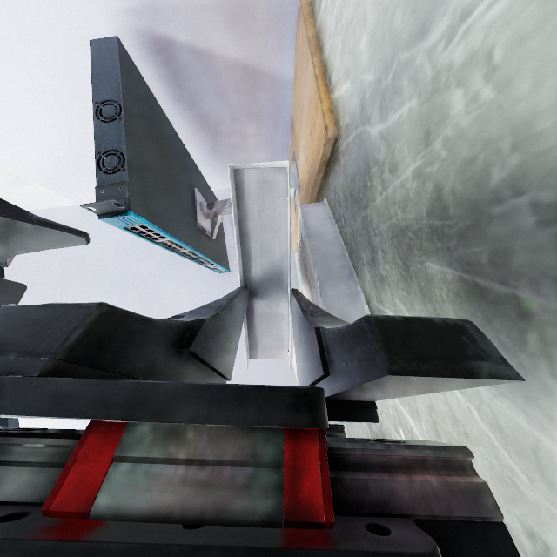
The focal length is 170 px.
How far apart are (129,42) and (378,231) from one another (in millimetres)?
511

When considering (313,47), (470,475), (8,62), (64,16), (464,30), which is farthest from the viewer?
(8,62)

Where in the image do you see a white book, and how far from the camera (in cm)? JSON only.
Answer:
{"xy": [268, 183], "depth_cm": 12.0}

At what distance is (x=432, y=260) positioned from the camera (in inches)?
3.92

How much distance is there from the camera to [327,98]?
202 millimetres

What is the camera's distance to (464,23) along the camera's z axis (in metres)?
0.071

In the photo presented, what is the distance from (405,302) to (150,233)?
355 mm

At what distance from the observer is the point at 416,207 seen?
10.5 cm

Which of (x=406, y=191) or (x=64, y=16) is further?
(x=64, y=16)

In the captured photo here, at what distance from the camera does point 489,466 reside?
0.083 metres

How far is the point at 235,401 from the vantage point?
0.070 feet

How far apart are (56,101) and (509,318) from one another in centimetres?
73.8

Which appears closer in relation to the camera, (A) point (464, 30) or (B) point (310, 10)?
(A) point (464, 30)

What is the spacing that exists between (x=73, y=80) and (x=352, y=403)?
2.144 ft

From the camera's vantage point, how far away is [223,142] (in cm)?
49.7

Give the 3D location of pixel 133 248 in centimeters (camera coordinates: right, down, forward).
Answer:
(-61.2, -12.7, 71.6)

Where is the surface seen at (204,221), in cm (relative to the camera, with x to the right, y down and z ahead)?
(-20.2, -15.5, 45.9)

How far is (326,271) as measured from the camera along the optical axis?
0.660 feet
